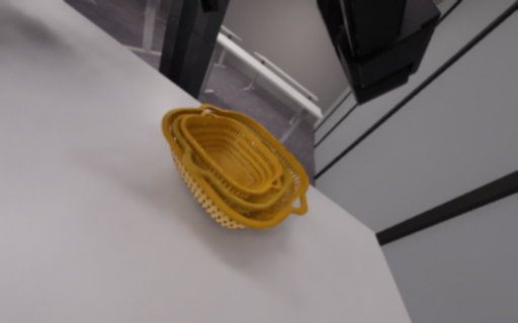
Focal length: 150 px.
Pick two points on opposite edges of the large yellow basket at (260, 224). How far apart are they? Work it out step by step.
Real size ≈ 19.0 cm
Edge pixels: (174, 109), (284, 218)
Apparent size = √((284 - 174)² + (218 - 109)²) = 155 px
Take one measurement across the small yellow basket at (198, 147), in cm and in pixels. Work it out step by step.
Real size ≈ 13.7 cm
Edge pixels: (193, 115), (268, 189)
Apparent size = √((268 - 193)² + (189 - 115)²) = 105 px
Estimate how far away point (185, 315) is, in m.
0.130
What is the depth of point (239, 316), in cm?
14.8
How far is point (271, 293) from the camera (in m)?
0.177
